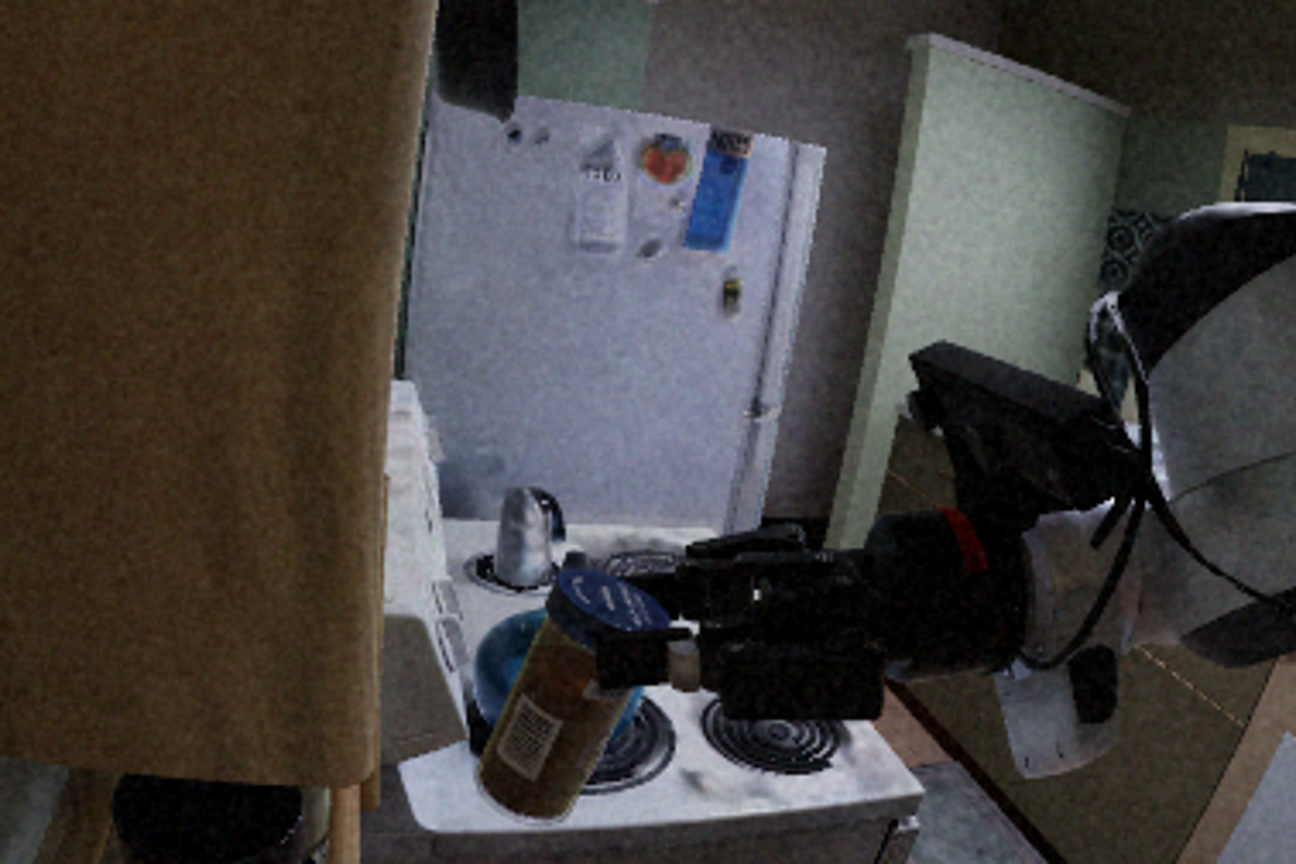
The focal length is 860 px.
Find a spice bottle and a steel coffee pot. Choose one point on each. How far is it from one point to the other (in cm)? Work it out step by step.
Spice bottle: at (533, 776), depth ≈ 34.0 cm
Steel coffee pot: at (519, 540), depth ≈ 124.2 cm
Difference in the image plane ≈ 10.0 cm
Depth difference = 124.2 - 34.0 = 90.2 cm
Total distance = √(difference in the image plane² + depth difference²) = √(10.0² + 90.2²) = 90.8 cm
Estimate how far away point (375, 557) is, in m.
0.13
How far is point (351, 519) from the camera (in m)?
0.13
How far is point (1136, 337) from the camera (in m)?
0.30
